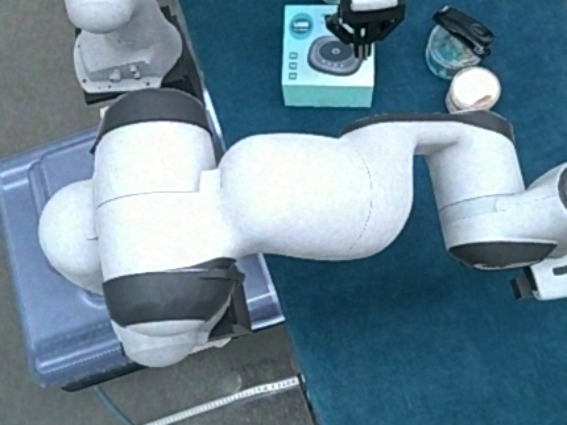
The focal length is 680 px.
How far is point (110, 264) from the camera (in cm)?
55.7
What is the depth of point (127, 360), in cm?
159.1
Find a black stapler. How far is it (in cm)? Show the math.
Position in the image: (452, 25)
Endpoints: (440, 7), (490, 49)
Size in pixels = sqrt((490 - 440)**2 + (49 - 7)**2) = 65 px
Physical size ~ 12.1 cm
Distance from the camera = focal length * physical size / size in pixels = 680 * 12.1 / 65 = 126.6 cm
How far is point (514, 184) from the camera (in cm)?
73.9
